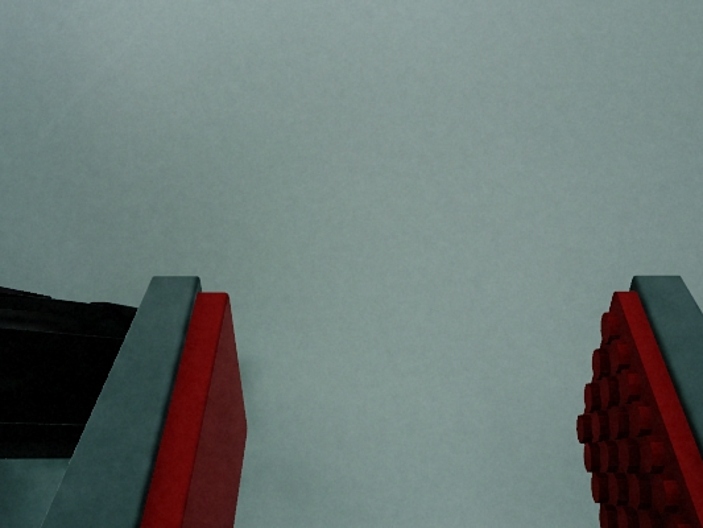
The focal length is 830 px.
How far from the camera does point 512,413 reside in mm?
191

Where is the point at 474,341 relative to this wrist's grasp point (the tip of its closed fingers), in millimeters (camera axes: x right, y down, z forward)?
(22, 7, 108)

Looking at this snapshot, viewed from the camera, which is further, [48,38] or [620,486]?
[48,38]

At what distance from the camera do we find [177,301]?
0.260ft

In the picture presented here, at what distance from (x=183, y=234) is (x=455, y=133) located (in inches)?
3.76

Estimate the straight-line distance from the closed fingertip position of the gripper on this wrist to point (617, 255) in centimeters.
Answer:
10.0

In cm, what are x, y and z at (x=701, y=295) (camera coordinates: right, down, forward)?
(7.0, 0.6, 16.4)

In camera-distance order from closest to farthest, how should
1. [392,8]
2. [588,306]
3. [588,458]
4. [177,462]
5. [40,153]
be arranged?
1. [177,462]
2. [588,458]
3. [588,306]
4. [392,8]
5. [40,153]

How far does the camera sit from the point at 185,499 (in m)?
0.063

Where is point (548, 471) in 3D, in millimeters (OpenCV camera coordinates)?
(45, 47, 188)

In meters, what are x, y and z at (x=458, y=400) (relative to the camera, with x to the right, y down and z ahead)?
(0.026, 0.033, 0.199)

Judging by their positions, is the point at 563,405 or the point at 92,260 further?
the point at 92,260

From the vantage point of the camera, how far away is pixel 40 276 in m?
0.292

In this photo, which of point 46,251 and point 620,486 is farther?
point 46,251

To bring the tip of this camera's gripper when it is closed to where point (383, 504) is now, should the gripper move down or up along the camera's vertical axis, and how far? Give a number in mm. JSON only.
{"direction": "down", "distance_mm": 51}

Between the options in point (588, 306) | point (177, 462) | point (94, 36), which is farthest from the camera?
point (94, 36)

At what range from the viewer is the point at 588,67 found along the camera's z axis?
0.173m

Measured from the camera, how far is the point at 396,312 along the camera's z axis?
0.680 feet

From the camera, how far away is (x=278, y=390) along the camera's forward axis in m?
0.233

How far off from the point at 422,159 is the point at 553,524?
9.0 cm

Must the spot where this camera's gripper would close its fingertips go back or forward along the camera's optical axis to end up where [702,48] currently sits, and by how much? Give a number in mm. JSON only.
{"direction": "forward", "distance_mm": 72}

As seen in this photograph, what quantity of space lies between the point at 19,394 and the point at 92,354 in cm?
2.0

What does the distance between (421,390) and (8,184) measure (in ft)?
0.585

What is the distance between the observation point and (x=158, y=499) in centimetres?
6.3

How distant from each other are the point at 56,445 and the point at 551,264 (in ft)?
0.438

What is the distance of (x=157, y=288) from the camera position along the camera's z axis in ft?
0.265

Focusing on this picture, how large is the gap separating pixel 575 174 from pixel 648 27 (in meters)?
0.033
